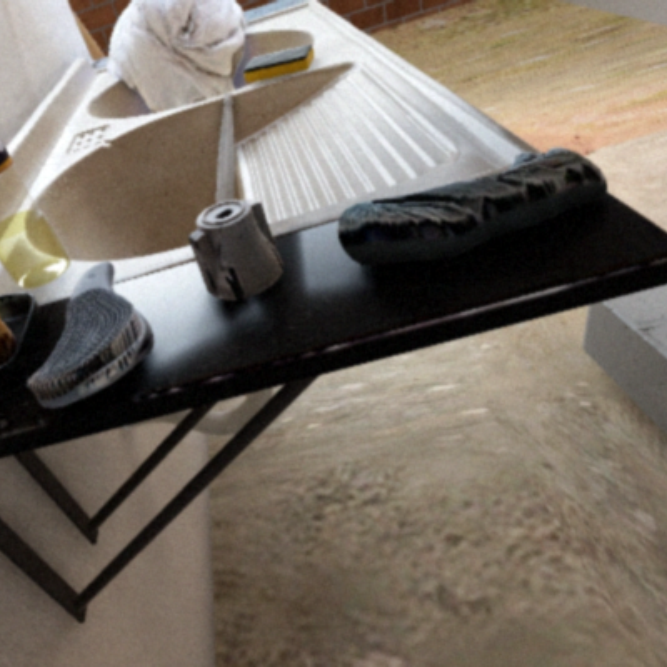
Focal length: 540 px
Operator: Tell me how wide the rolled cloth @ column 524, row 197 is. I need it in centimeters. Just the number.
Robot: 4.5
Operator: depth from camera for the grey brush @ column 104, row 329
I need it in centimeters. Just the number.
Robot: 35.9
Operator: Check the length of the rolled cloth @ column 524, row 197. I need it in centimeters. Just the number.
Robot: 18.0
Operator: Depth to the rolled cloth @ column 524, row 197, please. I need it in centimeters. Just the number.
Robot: 35.3
